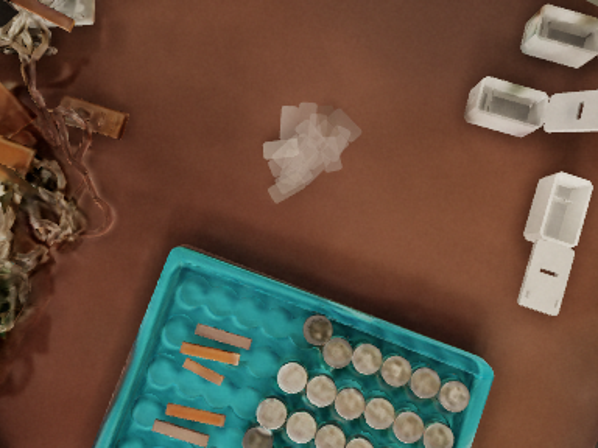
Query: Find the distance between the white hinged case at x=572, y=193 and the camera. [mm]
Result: 168
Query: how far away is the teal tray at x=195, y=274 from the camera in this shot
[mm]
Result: 163
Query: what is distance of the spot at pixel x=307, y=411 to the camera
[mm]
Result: 155
